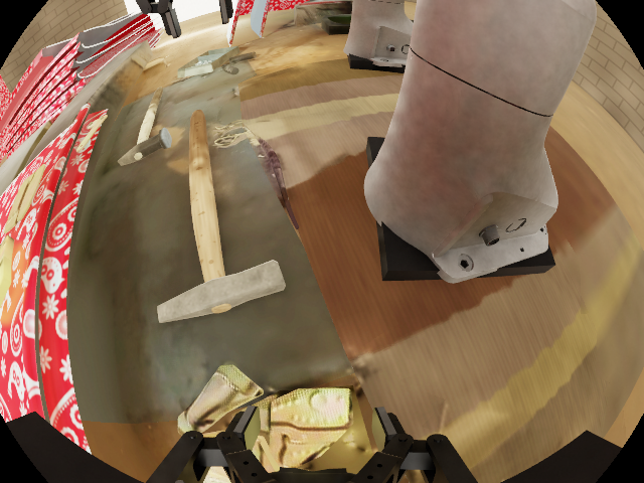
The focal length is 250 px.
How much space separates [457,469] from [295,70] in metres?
0.596

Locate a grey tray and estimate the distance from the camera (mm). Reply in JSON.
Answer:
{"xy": [217, 55], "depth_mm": 510}

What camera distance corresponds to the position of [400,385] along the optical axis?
0.166 metres

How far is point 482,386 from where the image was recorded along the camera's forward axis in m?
0.158

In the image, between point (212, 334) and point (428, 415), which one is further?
point (212, 334)

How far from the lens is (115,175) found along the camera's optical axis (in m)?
0.299

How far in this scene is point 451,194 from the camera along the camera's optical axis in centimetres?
14.8

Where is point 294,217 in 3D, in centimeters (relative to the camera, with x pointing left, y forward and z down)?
(2.7, 24.0, -2.3)

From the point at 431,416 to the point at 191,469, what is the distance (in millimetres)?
170

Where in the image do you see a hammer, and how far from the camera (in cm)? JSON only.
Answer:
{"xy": [213, 291], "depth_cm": 18.2}

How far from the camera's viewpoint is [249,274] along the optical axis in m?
0.193

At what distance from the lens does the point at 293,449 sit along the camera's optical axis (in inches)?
5.27

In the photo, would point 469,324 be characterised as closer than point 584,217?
Yes

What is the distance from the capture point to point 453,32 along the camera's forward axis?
0.081m

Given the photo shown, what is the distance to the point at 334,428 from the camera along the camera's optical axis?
0.470 ft

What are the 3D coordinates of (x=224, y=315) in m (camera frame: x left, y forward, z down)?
(0.084, 0.199, 0.064)

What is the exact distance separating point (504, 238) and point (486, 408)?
155 mm

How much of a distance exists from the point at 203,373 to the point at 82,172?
0.718 feet

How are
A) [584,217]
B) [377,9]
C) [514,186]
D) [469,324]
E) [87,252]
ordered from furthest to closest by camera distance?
1. [377,9]
2. [584,217]
3. [87,252]
4. [469,324]
5. [514,186]

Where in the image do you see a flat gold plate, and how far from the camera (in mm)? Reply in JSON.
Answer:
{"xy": [302, 440], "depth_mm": 138}
